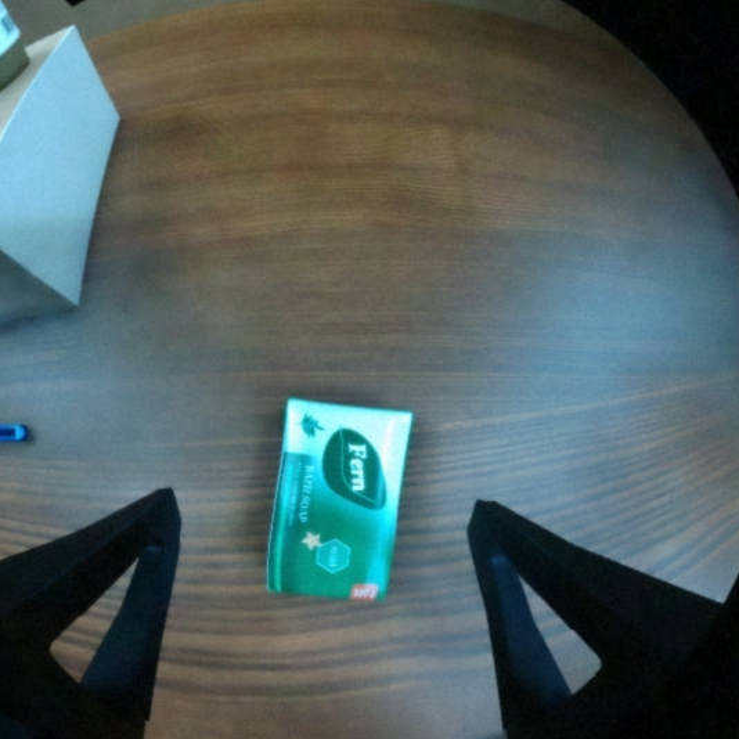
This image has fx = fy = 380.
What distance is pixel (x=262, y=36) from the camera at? 10.5 inches
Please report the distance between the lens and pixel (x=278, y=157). 8.9 inches
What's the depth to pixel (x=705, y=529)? 7.8 inches
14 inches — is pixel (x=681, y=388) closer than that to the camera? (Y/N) Y
